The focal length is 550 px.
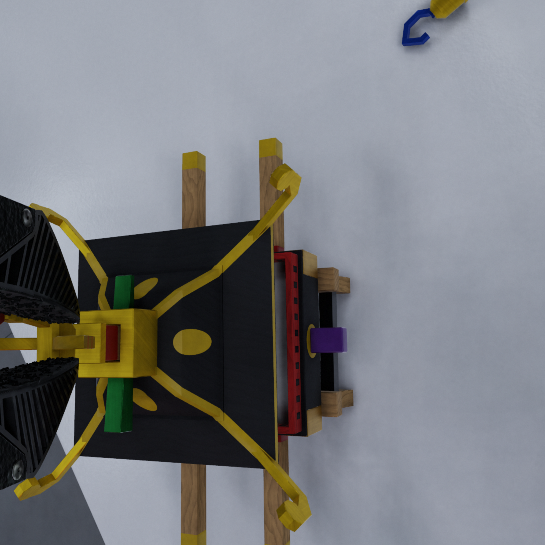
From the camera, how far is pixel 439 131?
0.411 metres

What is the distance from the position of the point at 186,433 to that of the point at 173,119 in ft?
1.030

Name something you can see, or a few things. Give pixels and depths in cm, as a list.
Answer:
- toy (339, 339): 35.0 cm
- green bar (123, 418): 26.4 cm
- roof (189, 362): 27.7 cm

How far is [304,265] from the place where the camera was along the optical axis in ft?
1.172

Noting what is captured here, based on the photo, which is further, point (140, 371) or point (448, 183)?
point (448, 183)

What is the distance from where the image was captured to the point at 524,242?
0.380 m

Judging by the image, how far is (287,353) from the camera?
0.338m

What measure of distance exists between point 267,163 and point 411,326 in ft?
0.513

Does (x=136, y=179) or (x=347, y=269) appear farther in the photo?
(x=136, y=179)

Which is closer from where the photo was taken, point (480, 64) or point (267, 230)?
point (267, 230)

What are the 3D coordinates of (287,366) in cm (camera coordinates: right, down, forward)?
(0.9, 5.9, 35.0)

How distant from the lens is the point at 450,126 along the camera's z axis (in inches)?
16.09

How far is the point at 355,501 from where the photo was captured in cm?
40.5

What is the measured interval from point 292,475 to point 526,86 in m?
0.332

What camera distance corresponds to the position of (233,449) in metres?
0.284

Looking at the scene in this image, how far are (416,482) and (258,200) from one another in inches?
9.75

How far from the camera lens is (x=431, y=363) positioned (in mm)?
395

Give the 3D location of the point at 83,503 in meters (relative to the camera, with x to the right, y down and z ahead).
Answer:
(-0.497, 0.608, 1.466)
